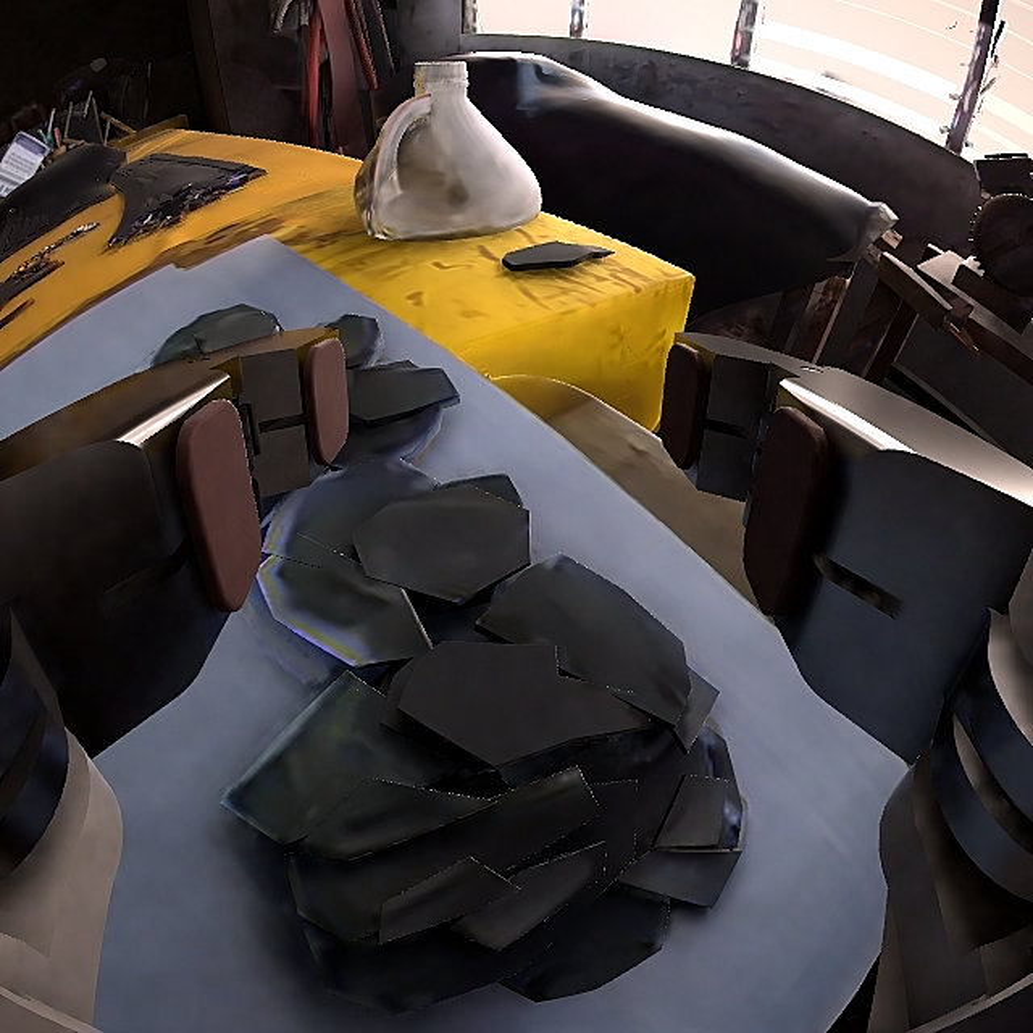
- 0.04 m wide hole, the dark grey slab at pixel x=410, y=549 pass or not
(yes/no)
- no
- Please report the distance between the lens and the black strands at pixel x=189, y=178. Tell me briefly.
- About 0.537 m.
- Which sits closer to the camera, the white plastic jug or the dark grey slab at pixel x=410, y=549, in this frame? Tell me briefly.
- The dark grey slab, I think.
